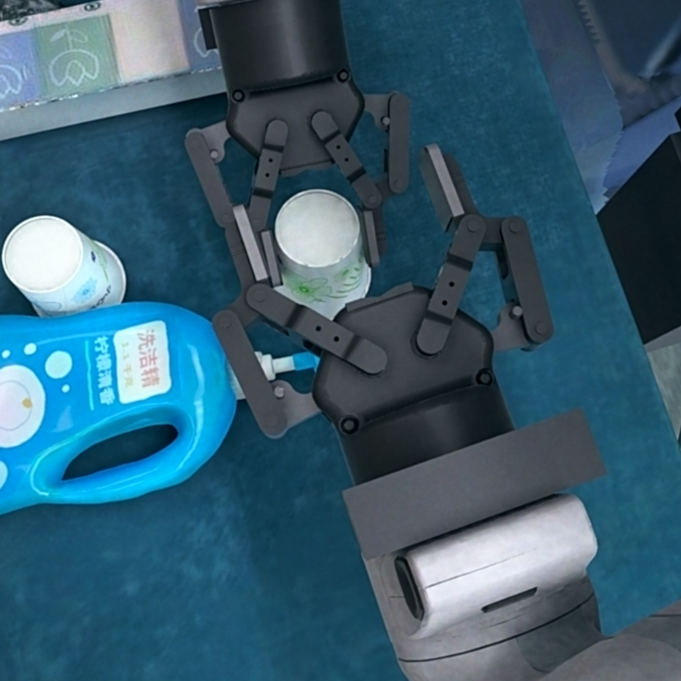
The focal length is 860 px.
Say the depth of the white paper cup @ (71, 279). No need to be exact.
0.57 m
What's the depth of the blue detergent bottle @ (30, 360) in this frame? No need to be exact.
0.58 m
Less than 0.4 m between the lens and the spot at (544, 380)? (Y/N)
N
